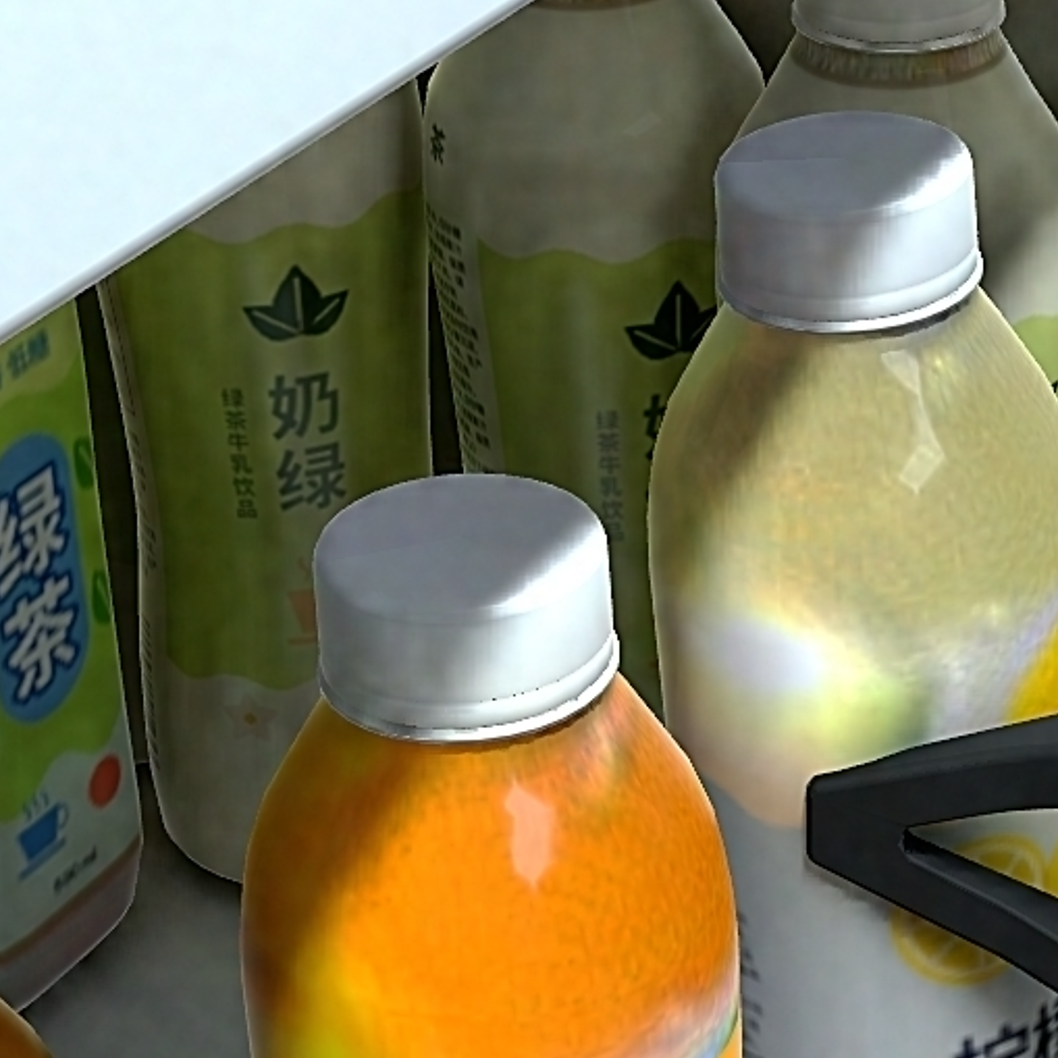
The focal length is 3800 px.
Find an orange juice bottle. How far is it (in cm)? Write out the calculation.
Position in the image: (460, 1032)
Edge pixels: (251, 1052), (741, 1031)
Size in pixels = √((741 − 251)² + (1052 − 1031)²) = 490 px
Real size ≈ 6.5 cm
Depth = focal length × real size / size in pixels = 3800 × 6.5 / 490 = 50.4 cm
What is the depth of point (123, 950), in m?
0.754
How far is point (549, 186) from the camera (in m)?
0.679
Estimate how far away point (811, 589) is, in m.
0.550
